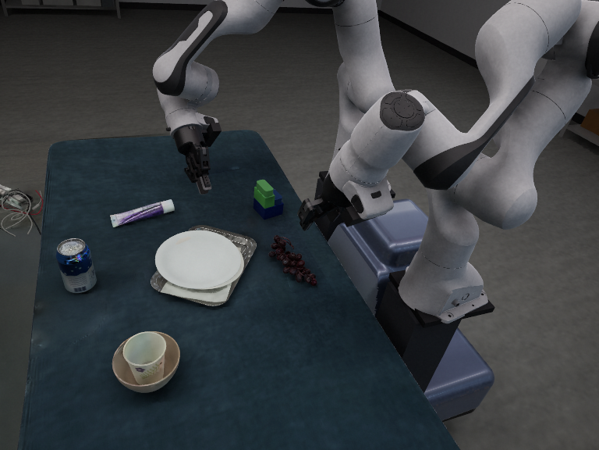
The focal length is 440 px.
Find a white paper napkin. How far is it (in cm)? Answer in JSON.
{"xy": [175, 290], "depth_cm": 100.4}
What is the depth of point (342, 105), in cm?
130.6
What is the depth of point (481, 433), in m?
1.69
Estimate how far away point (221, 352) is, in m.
0.91
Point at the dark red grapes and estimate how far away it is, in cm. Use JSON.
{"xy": [292, 258], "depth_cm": 110.0}
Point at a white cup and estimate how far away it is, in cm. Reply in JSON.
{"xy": [150, 344], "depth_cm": 84.7}
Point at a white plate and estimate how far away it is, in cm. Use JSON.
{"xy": [198, 258], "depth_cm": 110.4}
